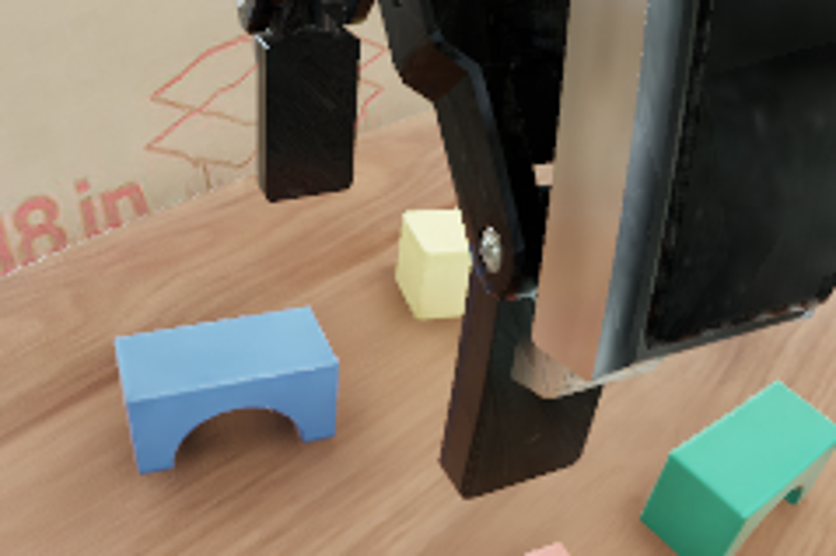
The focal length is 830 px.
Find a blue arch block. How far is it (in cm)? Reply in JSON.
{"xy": [159, 417], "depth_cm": 22.1}
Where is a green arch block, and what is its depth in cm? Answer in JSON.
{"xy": [725, 480], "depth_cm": 20.3}
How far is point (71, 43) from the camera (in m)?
0.32
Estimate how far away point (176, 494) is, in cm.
22.9
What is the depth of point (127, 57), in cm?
33.6
